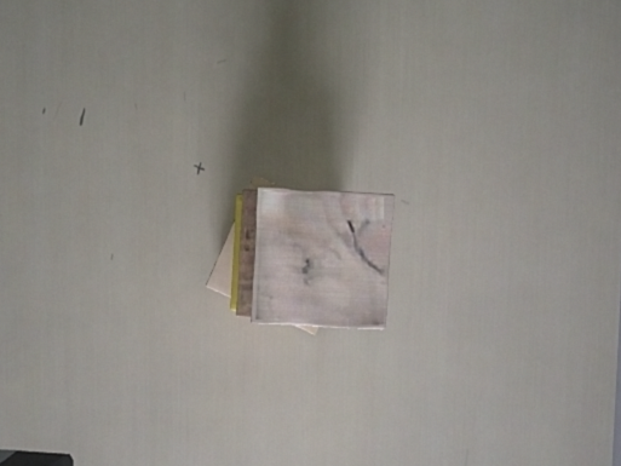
(1) What's the distance from my viewpoint to the smallest wooden cube at column 337, row 248 (cm)?
Solution: 12.4 cm.
(2) depth of the point at column 387, row 199
Measure in cm.
Solution: 12.6 cm.
(3) Could you estimate how far the point at column 310, row 443 is from the camera (cm)?
Solution: 35.2 cm.
(4) Compare the depth of the point at column 35, row 300 and the point at column 442, row 90; which is closer to the camera?
Solution: The point at column 35, row 300.
(5) What distance separates the point at column 0, row 236 from the camera (cm)?
Solution: 32.7 cm.
(6) what is distance between the point at column 442, row 90 and the smallest wooden cube at column 337, row 248
Measure in cm.
Solution: 30.0 cm.
(7) The point at column 235, row 53 — depth (cm)?
Solution: 35.8 cm.
